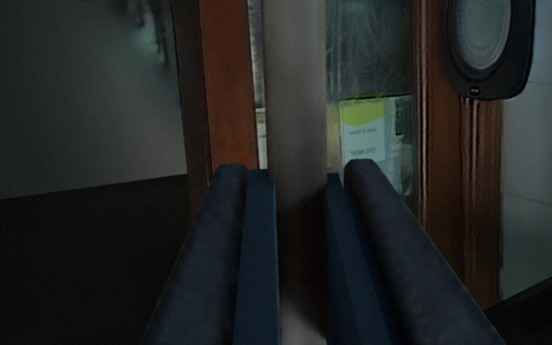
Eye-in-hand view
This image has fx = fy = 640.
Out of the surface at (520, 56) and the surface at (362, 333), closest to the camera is the surface at (362, 333).
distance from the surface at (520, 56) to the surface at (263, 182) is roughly 1.102 meters
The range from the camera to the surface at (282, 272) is 0.075 meters.
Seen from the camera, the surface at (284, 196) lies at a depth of 0.071 meters.
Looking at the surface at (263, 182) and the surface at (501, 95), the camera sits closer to the surface at (263, 182).
